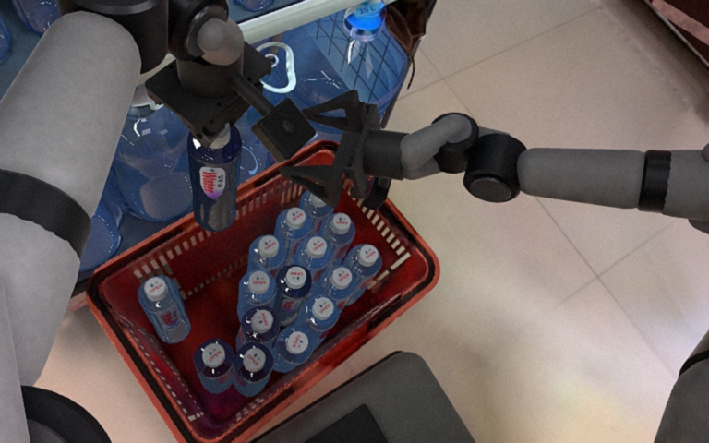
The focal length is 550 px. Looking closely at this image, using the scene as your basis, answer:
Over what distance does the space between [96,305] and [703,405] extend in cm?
72.7

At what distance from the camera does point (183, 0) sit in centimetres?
36.8

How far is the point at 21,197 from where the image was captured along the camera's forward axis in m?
0.237

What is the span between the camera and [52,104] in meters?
0.266

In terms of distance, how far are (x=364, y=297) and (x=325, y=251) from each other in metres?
0.254

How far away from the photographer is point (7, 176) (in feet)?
0.783

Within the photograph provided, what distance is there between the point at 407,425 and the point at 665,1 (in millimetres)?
1317

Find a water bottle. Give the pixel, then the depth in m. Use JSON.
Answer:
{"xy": [299, 348], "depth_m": 0.816}

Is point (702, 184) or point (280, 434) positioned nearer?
point (702, 184)

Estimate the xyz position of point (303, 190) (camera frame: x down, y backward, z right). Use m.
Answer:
(-0.057, -1.014, -0.095)

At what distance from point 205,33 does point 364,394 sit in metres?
0.650

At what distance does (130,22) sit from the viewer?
12.64 inches

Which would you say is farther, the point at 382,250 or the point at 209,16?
the point at 382,250

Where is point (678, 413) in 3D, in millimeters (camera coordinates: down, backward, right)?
(114, -323, 192)

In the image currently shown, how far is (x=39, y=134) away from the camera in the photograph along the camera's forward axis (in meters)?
0.255

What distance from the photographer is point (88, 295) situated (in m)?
0.771

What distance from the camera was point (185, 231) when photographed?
0.837 metres

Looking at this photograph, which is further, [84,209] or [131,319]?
[131,319]
